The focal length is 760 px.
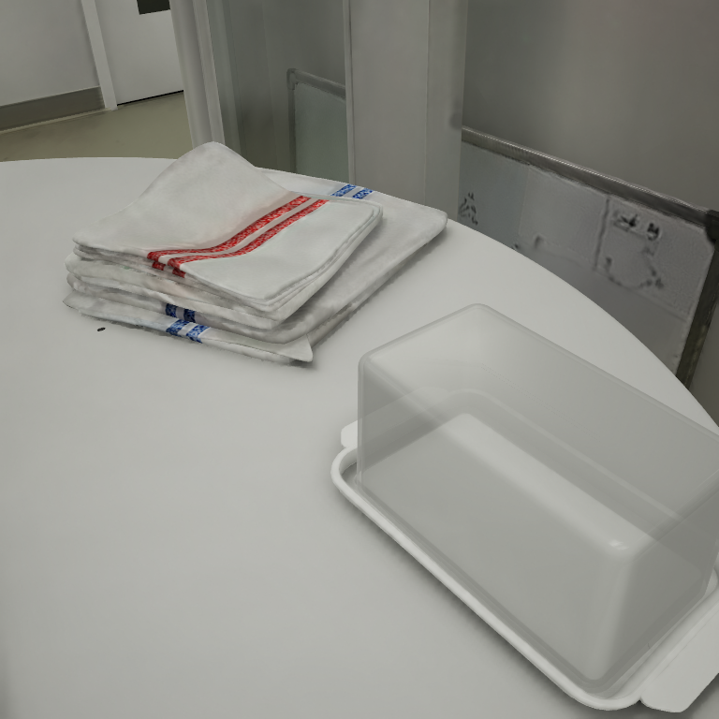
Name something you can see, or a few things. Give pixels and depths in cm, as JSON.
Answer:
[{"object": "folded towel", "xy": [162, 251], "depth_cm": 44.0}, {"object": "plastic container", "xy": [683, 677], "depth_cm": 25.7}]

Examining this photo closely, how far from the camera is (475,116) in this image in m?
1.148

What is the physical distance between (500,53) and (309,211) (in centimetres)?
67.9

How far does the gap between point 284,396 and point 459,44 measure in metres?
0.478

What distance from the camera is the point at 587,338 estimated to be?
1.477 ft

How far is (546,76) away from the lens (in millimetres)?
1010

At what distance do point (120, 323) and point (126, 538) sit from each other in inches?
7.16

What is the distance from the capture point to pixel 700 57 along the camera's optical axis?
82.9 centimetres

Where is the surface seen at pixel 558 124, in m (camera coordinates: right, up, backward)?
(0.268, 0.316, -1.023)

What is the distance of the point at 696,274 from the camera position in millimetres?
914

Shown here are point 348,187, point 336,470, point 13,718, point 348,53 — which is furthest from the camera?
point 348,53

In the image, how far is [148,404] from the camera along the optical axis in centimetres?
41.2

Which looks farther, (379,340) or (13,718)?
(379,340)

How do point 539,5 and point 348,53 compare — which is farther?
point 539,5

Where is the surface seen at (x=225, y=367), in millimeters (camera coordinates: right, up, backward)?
(-78, -5, -438)

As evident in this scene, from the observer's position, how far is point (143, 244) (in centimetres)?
44.8

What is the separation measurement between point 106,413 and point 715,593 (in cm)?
30.3

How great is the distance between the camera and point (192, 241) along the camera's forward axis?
477 millimetres
